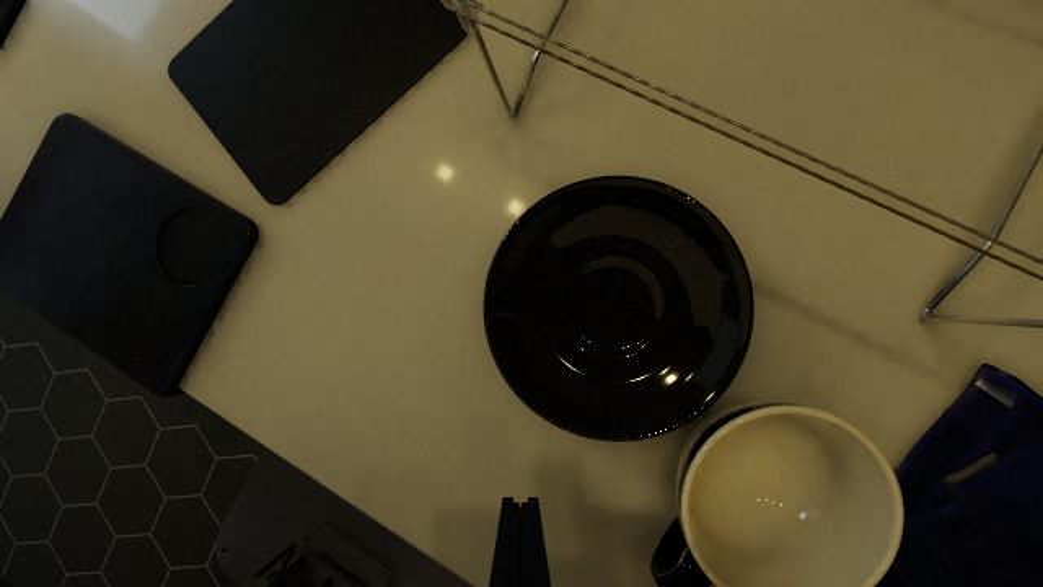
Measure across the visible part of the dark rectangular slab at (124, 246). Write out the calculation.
True size: about 14.8 cm
Opposite edges: (70, 337), (170, 170)
Apparent size = sqrt((170 - 70)^2 + (337 - 170)^2) = 195 px
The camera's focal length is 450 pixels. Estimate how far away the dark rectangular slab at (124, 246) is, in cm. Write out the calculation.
Distance from the camera = focal length * true size / apparent size = 450 * 14.8 / 195 = 34.2 cm
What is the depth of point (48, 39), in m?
0.36
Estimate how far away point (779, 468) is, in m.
0.28
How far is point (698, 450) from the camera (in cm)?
22.8
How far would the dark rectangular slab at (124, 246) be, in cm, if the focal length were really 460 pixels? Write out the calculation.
Distance from the camera = focal length * true size / apparent size = 460 * 14.8 / 195 = 34.9 cm
